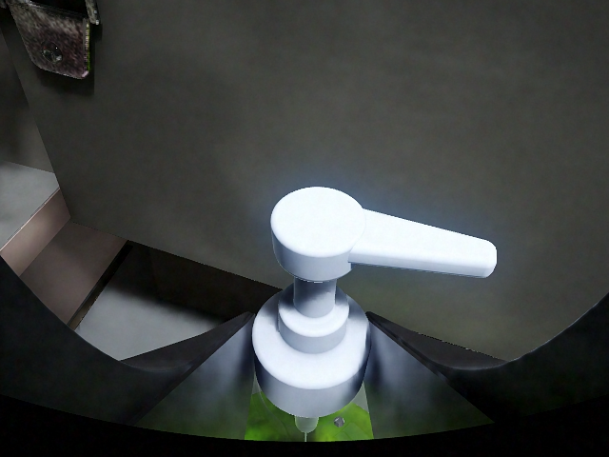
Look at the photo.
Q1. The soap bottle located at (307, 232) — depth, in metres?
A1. 0.084 m

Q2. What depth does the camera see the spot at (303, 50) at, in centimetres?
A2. 12.4 cm

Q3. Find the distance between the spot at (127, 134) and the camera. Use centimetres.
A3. 16.5 cm

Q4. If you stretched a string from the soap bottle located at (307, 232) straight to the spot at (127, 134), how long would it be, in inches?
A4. 4.2 in

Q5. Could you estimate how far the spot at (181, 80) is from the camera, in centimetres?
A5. 14.2 cm

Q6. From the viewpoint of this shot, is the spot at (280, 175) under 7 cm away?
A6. No

